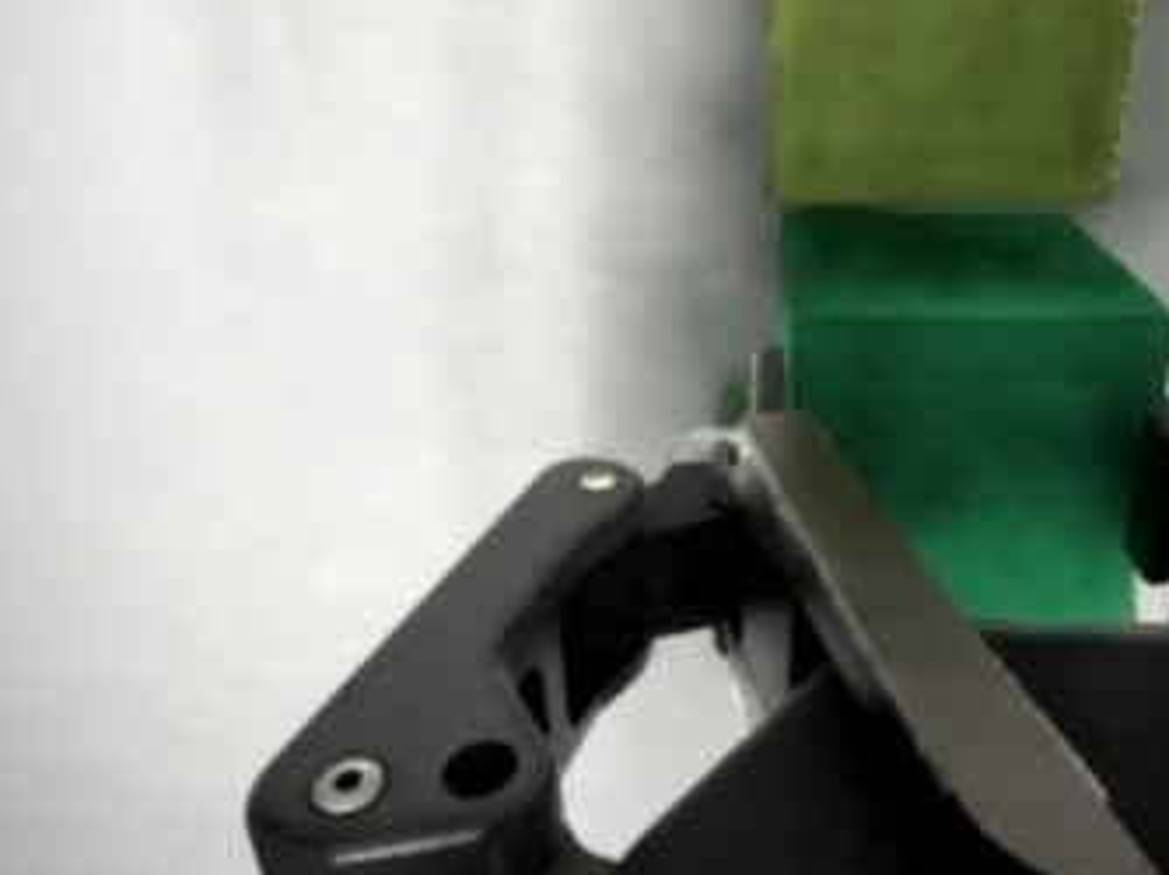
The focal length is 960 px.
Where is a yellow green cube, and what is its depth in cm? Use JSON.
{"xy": [897, 43], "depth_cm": 14.4}
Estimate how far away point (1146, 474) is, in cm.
13.7
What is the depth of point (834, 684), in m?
0.089
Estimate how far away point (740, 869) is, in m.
0.071
